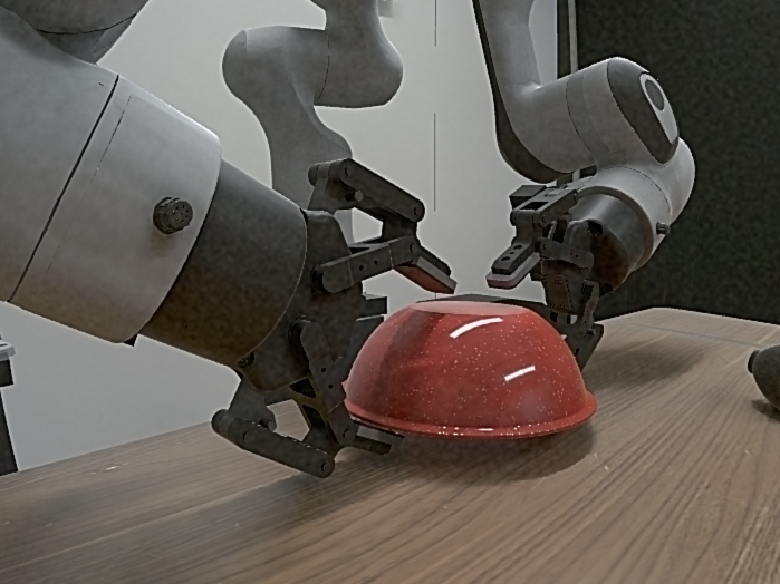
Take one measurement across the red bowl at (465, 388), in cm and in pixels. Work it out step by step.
True size ≈ 13.2 cm
Opposite edges: (350, 370), (580, 370)
Apparent size = 580 - 350 = 230 px
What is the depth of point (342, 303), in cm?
24.7
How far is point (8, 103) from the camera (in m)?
0.103
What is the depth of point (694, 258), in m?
1.888
